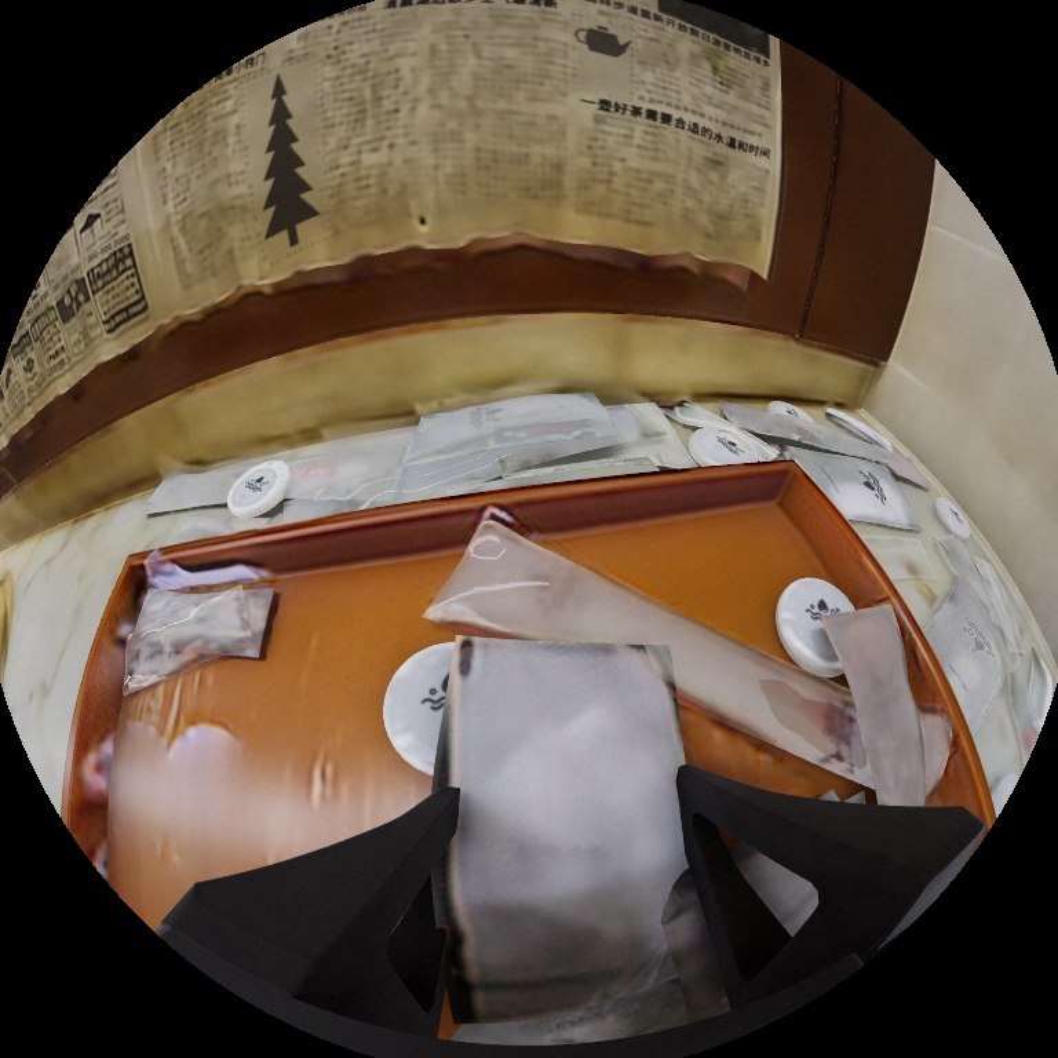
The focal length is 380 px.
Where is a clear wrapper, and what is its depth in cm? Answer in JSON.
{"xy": [166, 644], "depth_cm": 10.1}
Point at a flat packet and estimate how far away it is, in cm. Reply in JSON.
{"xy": [531, 409], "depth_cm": 19.6}
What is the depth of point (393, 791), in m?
0.086
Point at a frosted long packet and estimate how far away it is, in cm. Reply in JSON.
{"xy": [787, 703], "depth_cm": 9.4}
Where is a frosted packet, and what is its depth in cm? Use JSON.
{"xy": [586, 807], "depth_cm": 7.2}
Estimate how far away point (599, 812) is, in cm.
7.2
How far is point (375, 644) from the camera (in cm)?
12.0
